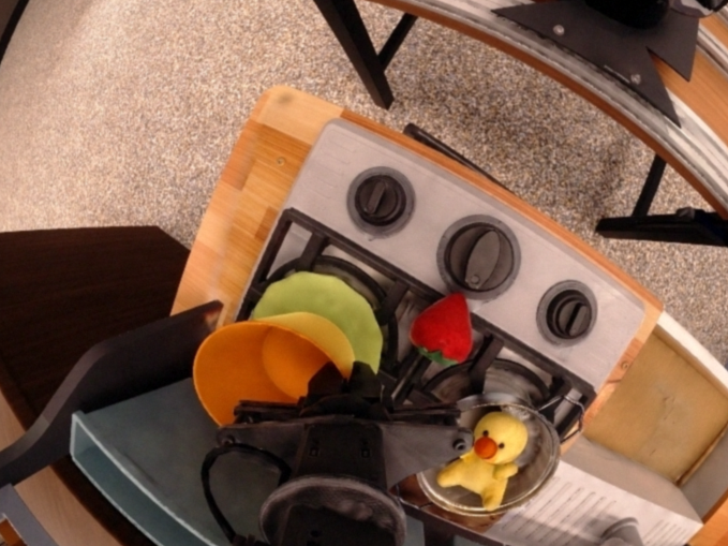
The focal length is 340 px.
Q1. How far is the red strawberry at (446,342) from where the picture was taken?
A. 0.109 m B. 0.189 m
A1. B. 0.189 m

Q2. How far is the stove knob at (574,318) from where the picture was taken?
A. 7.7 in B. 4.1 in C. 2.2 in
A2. A. 7.7 in

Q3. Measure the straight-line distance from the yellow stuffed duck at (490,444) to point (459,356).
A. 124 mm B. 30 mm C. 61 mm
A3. C. 61 mm

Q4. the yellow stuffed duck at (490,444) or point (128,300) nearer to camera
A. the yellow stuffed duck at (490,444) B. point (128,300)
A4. A. the yellow stuffed duck at (490,444)

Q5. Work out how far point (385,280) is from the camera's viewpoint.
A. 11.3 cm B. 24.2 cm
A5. B. 24.2 cm

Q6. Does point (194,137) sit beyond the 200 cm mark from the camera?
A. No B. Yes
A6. A. No

